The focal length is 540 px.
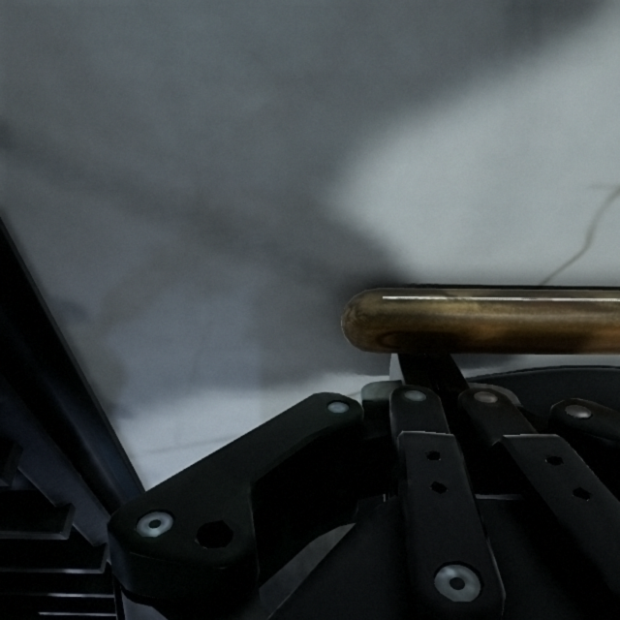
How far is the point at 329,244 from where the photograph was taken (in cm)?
13.4

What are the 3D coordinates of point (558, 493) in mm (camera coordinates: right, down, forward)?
(39, 29, 86)

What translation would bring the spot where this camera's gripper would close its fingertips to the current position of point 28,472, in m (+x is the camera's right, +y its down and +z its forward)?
(-0.132, 0.040, 0.023)

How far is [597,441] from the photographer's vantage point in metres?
0.111

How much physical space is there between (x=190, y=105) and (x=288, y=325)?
0.074 m

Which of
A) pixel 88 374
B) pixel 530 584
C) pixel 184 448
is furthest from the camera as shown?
pixel 184 448

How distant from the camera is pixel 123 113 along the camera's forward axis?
106 millimetres

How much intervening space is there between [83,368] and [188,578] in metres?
0.120

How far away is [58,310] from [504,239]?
12.3cm

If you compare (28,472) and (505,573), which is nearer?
(505,573)

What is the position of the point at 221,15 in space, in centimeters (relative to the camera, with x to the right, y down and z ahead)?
(-1.5, -5.0, 9.2)

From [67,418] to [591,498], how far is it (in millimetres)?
169

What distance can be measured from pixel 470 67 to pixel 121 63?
6.4 cm

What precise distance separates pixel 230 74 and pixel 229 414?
13.5cm

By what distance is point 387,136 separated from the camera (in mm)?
110

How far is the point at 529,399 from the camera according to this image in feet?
0.556

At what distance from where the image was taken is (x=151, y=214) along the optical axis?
127 mm

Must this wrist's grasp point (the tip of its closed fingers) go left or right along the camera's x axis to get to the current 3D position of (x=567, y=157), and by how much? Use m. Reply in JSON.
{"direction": "right", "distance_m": 0.022}

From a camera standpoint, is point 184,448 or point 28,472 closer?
point 28,472

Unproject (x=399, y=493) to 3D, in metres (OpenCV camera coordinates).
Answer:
(0.015, 0.031, 0.090)

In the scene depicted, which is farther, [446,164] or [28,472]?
[28,472]

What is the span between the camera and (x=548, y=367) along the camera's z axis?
0.179 metres

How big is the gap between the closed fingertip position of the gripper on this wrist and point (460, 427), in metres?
0.046

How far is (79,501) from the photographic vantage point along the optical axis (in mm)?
227

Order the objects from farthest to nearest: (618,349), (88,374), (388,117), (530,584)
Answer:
(88,374)
(618,349)
(388,117)
(530,584)

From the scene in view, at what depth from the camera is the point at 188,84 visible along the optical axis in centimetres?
10.2

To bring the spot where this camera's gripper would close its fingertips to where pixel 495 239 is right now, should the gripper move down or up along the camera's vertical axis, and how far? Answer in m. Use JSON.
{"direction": "up", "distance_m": 0.035}
